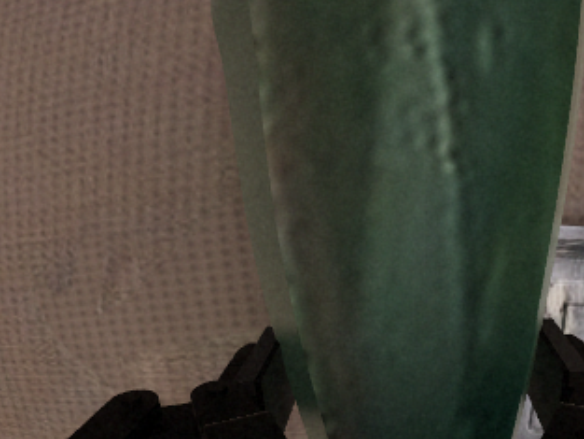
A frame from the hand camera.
(1) closest to cam between the point at <545, 406> and the point at <213, 432>?
Solution: the point at <213, 432>
(2) How far is the point at <551, 305> from me, looking through this camera?
Solution: 30.9 centimeters
(3) How far from the camera would you say the point at <471, 281> is?
Solution: 10.0 centimeters
(4) For this image, determine the depth of the point at <493, 225>.
Solution: 9.9 centimeters
(5) Which object has the greater depth, the point at <347, 296> or the point at <286, 355>?
Solution: the point at <286, 355>
(6) Work out how far the point at <213, 432> is from the point at <471, 281>.
Solution: 5.6 centimeters
